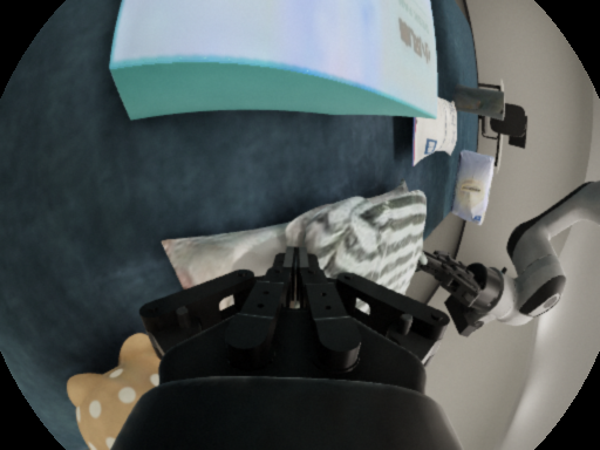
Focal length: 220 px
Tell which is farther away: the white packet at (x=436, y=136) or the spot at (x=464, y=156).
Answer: The spot at (x=464, y=156)
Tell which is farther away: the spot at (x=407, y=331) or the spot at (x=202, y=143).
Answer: The spot at (x=202, y=143)
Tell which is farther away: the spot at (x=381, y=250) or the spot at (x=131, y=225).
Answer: The spot at (x=381, y=250)
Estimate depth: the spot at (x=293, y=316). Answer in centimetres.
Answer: About 7.8 cm
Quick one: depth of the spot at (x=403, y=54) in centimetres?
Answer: About 7.6 cm
